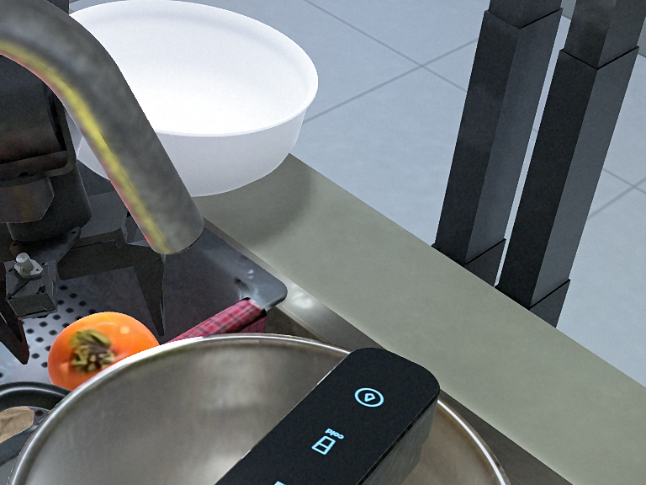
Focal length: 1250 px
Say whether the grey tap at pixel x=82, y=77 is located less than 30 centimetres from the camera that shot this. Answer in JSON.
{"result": false}
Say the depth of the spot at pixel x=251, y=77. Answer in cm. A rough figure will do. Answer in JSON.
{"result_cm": 106}
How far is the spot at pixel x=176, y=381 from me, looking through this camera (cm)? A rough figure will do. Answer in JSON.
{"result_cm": 82}
